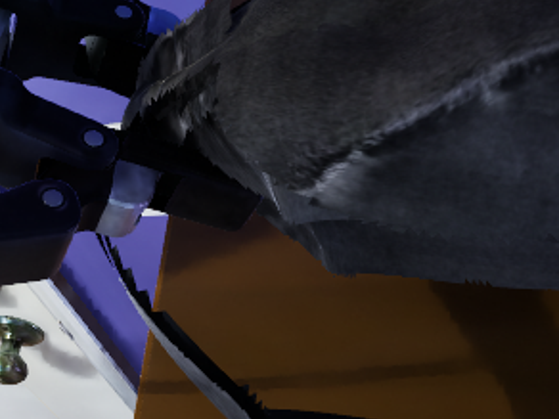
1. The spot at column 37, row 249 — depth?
19.6 cm
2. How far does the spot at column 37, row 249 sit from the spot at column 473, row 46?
10.1 cm
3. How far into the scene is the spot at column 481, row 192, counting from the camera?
16.5 cm
